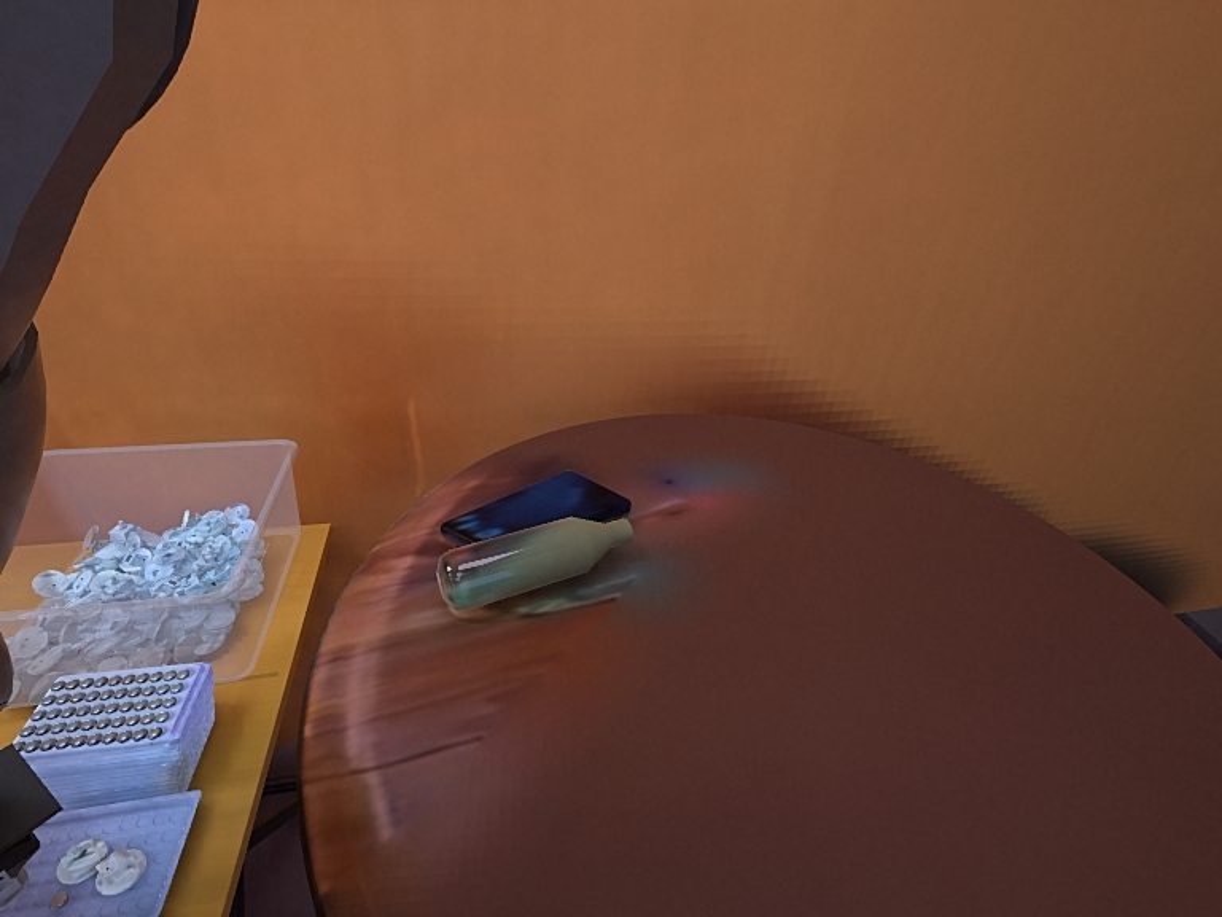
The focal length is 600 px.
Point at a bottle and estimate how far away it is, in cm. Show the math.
Pixel: (567, 554)
Opposite edges: (439, 586), (629, 525)
Span in the image = sqrt((629 - 439)^2 + (586 - 525)^2) = 200 px
Physical span ≈ 17.1 cm
Depth = focal length * physical span / span in the image = 600 * 17.1 / 200 = 51.3 cm
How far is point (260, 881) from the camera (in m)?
0.962
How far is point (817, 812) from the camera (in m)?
0.372
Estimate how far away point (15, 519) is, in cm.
20.6
